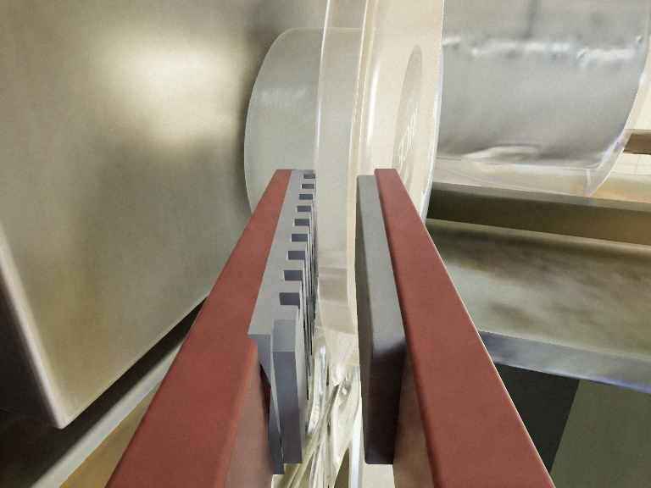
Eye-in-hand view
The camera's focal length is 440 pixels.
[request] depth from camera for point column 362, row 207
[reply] around 6.1 centimetres
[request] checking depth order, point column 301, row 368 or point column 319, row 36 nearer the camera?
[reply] point column 301, row 368
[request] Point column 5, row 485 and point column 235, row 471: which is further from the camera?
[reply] point column 5, row 485
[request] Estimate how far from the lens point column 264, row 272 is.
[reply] around 4.6 centimetres
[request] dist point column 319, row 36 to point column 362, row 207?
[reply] around 22.5 centimetres
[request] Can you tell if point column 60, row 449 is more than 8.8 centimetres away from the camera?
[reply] yes
